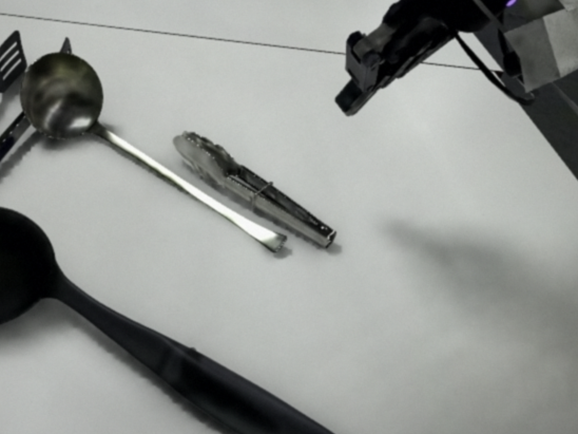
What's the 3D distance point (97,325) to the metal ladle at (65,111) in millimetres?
308 millimetres
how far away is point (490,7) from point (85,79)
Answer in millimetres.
414 millimetres
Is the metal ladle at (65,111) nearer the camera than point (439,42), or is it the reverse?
point (439,42)
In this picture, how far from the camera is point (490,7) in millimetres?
345 millimetres
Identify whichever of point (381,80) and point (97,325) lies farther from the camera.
point (381,80)
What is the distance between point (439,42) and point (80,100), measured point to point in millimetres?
386 millimetres
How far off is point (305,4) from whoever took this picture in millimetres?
985 millimetres
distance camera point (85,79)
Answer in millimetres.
557 millimetres
